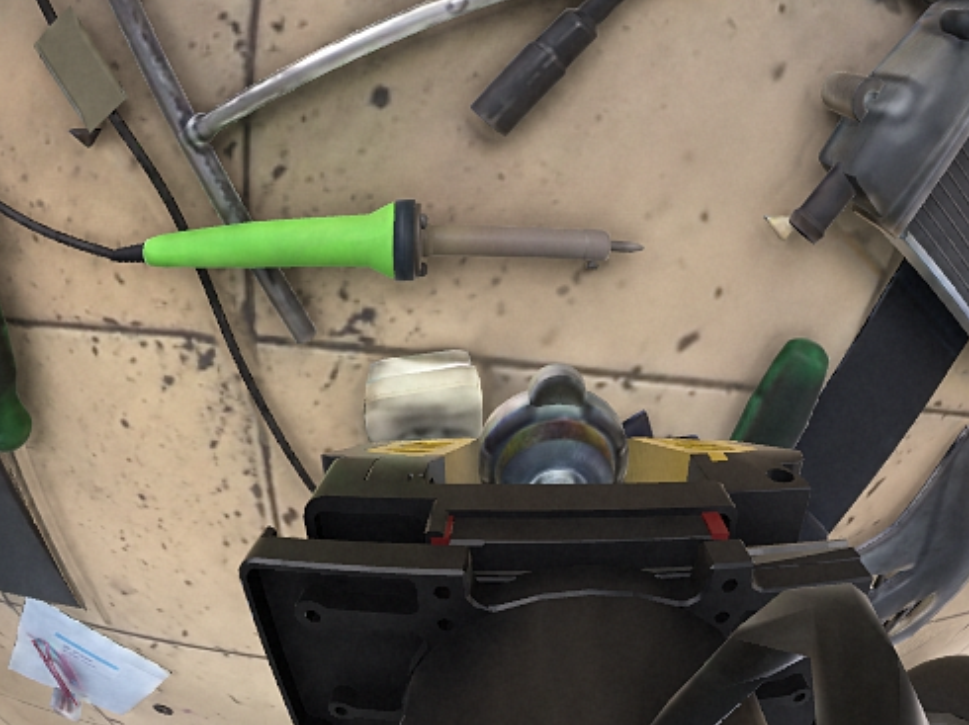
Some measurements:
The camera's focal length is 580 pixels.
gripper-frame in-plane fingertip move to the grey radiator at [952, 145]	Right 6.1 inches, up 4.5 inches.
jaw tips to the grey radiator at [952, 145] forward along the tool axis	1.1 inches.
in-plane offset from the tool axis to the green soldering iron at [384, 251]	Left 2.2 inches, up 2.4 inches.
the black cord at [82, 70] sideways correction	Left 6.8 inches.
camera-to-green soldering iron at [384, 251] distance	7.5 inches.
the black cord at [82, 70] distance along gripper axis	0.8 inches.
